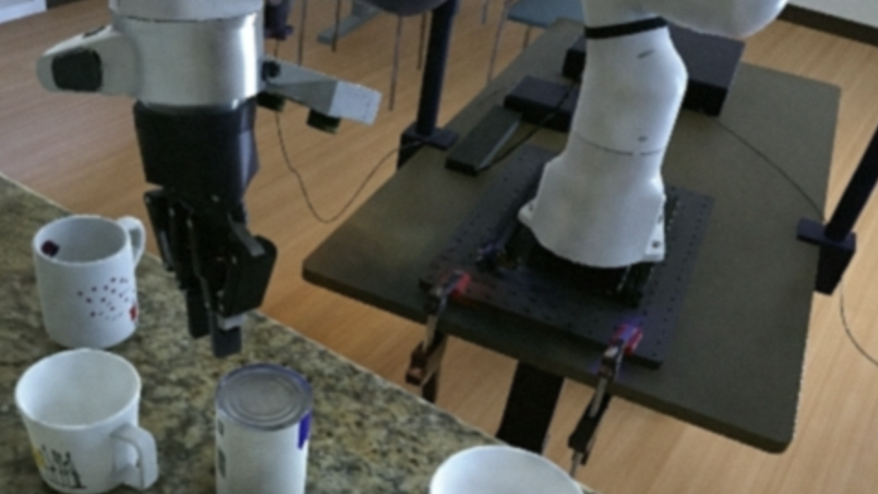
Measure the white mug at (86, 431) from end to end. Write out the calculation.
True size ≈ 12.0 cm
Edges: (67, 350), (102, 492)
Size in pixels = √((102 - 67)² + (492 - 350)²) = 146 px
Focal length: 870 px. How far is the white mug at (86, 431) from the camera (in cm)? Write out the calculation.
Depth = focal length × true size / size in pixels = 870 × 12.0 / 146 = 71.5 cm
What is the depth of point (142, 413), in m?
0.796
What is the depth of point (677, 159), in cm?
143.2
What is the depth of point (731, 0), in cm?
80.8
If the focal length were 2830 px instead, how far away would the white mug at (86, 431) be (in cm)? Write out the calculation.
Depth = focal length × true size / size in pixels = 2830 × 12.0 / 146 = 232.6 cm
